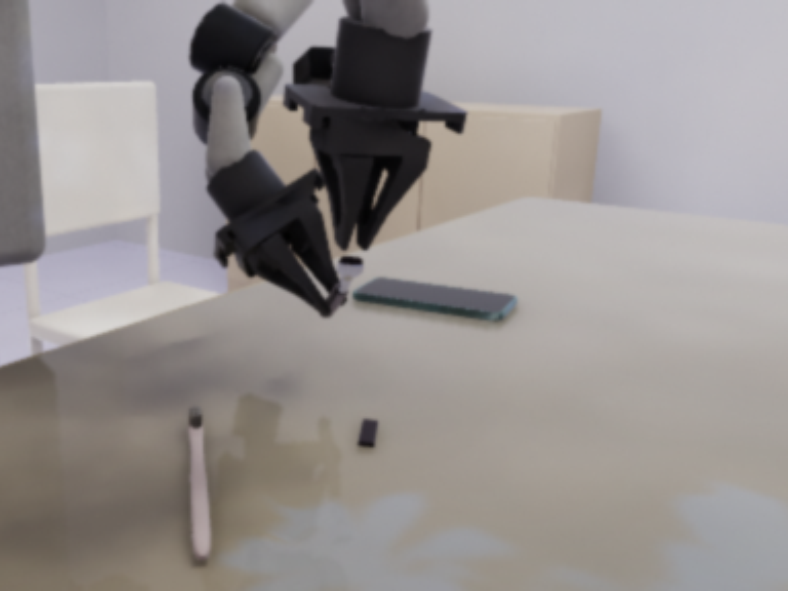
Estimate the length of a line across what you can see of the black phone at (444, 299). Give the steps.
Physical size ≈ 17.3 cm
Edges: (357, 288), (512, 309)
Apparent size = √((512 − 357)² + (309 − 288)²) = 156 px
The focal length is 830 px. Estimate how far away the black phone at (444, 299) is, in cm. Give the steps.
Distance = focal length × physical size / apparent size = 830 × 17.3 / 156 = 92.0 cm
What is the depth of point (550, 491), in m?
0.523
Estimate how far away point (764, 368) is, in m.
0.734
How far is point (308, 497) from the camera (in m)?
0.514
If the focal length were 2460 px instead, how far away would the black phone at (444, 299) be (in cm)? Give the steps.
Distance = focal length × physical size / apparent size = 2460 × 17.3 / 156 = 272.8 cm
